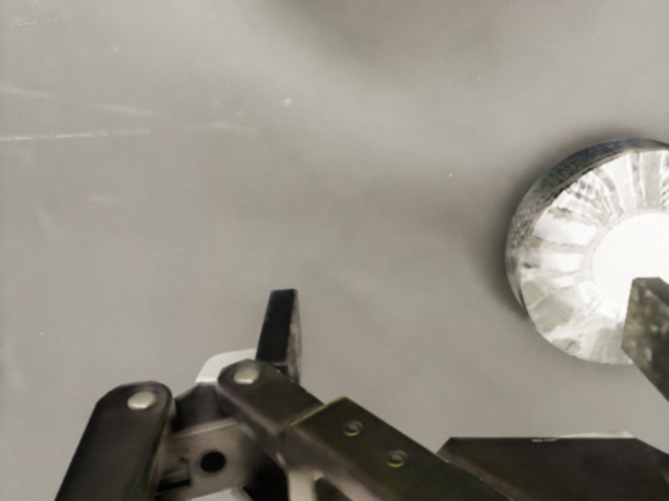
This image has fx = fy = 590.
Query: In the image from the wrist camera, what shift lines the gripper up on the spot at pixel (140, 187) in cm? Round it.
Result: 10 centimetres left, 2 centimetres up
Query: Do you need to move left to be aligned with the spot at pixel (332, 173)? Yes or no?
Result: yes
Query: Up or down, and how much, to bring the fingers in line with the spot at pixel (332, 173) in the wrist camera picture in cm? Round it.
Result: 3 centimetres up
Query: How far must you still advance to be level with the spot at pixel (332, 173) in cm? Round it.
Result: 3 centimetres
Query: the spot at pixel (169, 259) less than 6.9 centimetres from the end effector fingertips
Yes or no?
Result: no
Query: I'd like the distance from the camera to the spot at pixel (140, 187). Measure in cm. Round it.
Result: 19 centimetres
